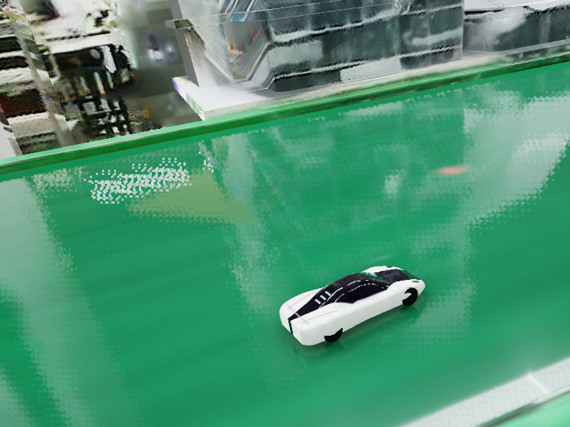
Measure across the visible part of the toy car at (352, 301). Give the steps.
Actual size ≈ 2.5 cm
Opposite edges: (340, 277), (362, 322)
Apparent size = √((362 − 340)² + (322 − 277)²) = 50 px
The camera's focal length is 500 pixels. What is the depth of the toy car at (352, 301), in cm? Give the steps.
Distance = focal length × actual size / apparent size = 500 × 2.5 / 50 = 25.0 cm
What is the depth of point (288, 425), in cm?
19.2
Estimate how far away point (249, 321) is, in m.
0.258
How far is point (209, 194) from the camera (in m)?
0.444
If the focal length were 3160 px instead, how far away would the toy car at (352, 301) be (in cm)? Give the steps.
Distance = focal length × actual size / apparent size = 3160 × 2.5 / 50 = 158.0 cm
